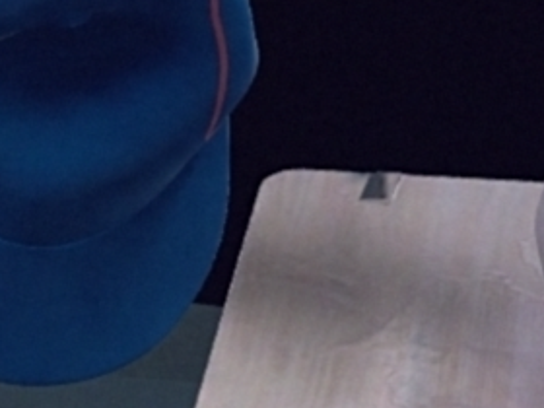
The depth of pixel 154,90 is 99.1 cm.
The segment joining pixel 8,90 and pixel 82,32 has a length of 3.9 cm.
Seen from the camera, pixel 8,90 lies at a depth of 100.8 cm.
